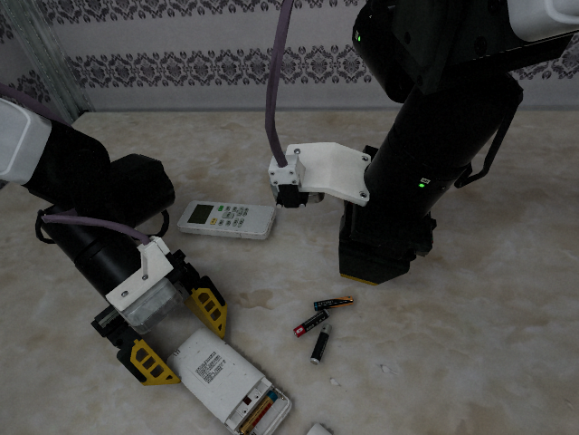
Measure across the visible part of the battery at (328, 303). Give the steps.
Physical span ≈ 4.4 cm
Edges: (314, 306), (353, 299)
Apparent span = √((353 − 314)² + (306 − 299)²) = 40 px
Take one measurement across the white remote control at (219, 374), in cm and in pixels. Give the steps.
Physical span ≈ 12.7 cm
Edges: (185, 340), (275, 430)
Apparent span = √((275 − 185)² + (430 − 340)²) = 127 px
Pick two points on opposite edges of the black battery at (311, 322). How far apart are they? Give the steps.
Physical span ≈ 4.3 cm
Edges: (294, 334), (328, 312)
Apparent span = √((328 − 294)² + (334 − 312)²) = 40 px
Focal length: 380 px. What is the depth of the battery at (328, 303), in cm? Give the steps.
Distance = focal length × physical span / apparent span = 380 × 4.4 / 40 = 41.8 cm
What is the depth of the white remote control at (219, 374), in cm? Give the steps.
Distance = focal length × physical span / apparent span = 380 × 12.7 / 127 = 38.0 cm
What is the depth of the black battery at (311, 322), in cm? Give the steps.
Distance = focal length × physical span / apparent span = 380 × 4.3 / 40 = 40.9 cm
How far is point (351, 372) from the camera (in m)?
0.371
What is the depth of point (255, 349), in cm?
40.0
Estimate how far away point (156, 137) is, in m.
0.733
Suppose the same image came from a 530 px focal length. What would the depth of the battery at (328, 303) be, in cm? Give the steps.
Distance = focal length × physical span / apparent span = 530 × 4.4 / 40 = 58.3 cm
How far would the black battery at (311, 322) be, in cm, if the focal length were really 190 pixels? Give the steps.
Distance = focal length × physical span / apparent span = 190 × 4.3 / 40 = 20.4 cm
